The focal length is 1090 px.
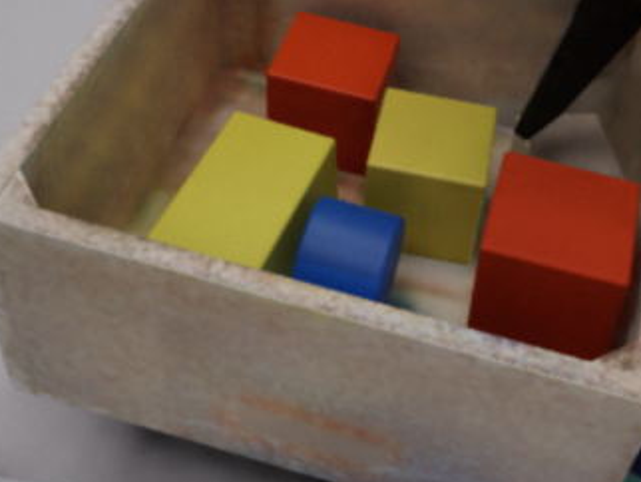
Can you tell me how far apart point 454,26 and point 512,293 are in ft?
0.356

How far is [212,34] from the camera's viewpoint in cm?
31.1

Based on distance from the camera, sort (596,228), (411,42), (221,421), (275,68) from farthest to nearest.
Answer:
(411,42)
(275,68)
(221,421)
(596,228)

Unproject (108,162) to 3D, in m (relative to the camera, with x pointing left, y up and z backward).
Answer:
(0.049, 0.018, -0.260)

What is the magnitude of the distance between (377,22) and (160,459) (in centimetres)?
13.2

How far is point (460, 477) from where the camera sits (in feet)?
0.724

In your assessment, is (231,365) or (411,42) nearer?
(231,365)

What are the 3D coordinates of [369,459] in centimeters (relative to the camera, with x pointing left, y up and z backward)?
(-1.0, -4.6, -22.7)

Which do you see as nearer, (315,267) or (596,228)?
(596,228)

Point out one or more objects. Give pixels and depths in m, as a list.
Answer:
- yellow block [446, 146]: 0.267 m

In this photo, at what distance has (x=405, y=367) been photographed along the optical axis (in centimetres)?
19.9

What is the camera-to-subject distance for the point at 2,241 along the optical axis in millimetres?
211

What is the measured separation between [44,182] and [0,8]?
208mm

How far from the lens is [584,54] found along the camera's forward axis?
226 millimetres

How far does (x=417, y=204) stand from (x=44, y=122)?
90 millimetres

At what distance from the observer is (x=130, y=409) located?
0.243 m

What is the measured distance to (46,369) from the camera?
0.242 metres

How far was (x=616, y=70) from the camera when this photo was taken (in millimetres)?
289
